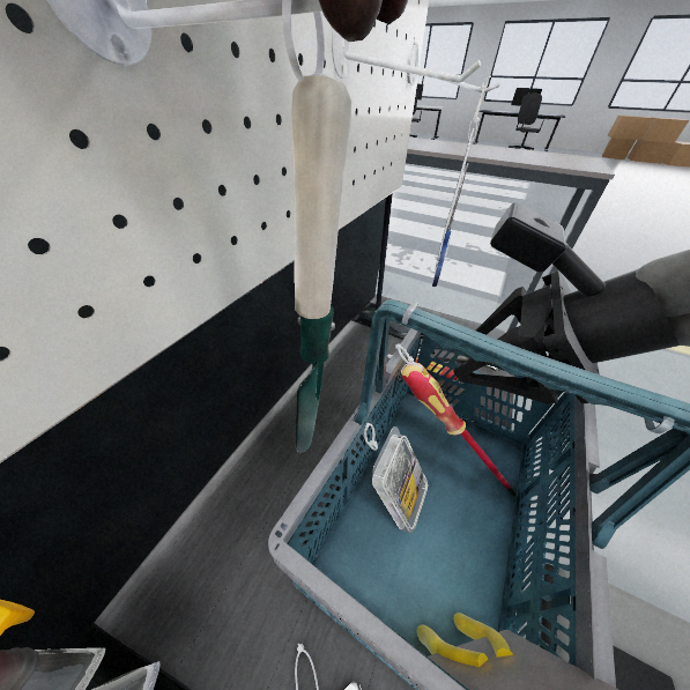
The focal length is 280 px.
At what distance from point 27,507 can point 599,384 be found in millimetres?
355

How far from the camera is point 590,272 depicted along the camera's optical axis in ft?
0.628

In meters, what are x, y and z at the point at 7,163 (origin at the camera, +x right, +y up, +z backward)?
(-0.106, 0.057, -0.090)

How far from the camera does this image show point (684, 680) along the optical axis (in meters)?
0.589

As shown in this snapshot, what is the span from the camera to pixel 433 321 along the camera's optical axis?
197mm

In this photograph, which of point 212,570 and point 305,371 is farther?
point 305,371

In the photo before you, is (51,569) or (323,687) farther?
(323,687)

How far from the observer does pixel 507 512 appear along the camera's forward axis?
34.1 cm

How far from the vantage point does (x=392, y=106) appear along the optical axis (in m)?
0.317

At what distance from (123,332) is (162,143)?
0.088 metres

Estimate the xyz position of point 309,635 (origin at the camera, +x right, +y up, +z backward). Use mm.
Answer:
(-32, -268, -269)

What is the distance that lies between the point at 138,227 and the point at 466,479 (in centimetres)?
41.5

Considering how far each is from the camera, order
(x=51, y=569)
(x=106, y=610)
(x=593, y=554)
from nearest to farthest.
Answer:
(x=593, y=554)
(x=51, y=569)
(x=106, y=610)

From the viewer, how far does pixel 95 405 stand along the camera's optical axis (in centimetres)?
20.3

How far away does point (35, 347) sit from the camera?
0.112m

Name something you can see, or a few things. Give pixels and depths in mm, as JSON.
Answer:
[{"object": "flat package", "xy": [443, 247], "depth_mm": 427}, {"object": "garden trowel", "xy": [311, 161], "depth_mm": 97}, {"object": "blue basket", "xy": [483, 528], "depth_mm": 329}, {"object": "small clear pack", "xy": [394, 476], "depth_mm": 295}]

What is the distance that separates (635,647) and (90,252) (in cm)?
113.5

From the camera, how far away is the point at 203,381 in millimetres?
293
